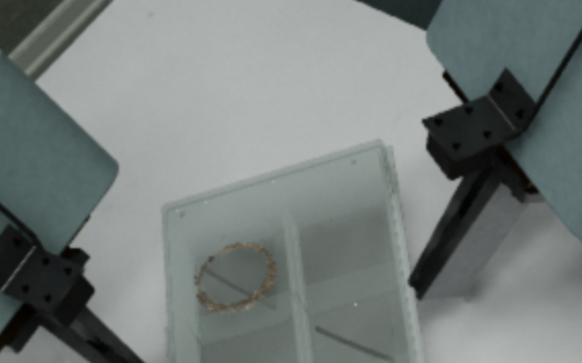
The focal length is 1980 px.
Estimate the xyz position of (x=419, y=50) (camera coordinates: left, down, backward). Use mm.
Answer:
(-72, -74, -1114)

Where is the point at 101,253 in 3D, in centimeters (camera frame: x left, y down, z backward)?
(10.6, 4.0, -110.4)

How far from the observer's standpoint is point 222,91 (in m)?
1.150

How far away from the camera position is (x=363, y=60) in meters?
1.124

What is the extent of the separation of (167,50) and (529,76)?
354mm

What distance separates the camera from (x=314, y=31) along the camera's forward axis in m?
1.153

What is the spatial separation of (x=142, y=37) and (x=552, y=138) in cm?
39.2

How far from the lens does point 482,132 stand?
0.890m

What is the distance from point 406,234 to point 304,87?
0.135 m

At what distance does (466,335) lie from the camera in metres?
0.982

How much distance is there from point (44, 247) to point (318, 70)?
0.251 meters

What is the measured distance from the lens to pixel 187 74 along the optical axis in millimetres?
1169

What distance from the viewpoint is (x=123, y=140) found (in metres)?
1.154

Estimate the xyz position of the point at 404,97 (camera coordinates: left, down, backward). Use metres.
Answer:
(-0.063, -0.046, -1.096)

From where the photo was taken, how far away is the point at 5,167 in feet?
3.059

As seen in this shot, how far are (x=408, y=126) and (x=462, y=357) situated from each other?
16.0cm

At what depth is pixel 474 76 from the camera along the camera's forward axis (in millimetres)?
916

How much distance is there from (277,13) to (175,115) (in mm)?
88
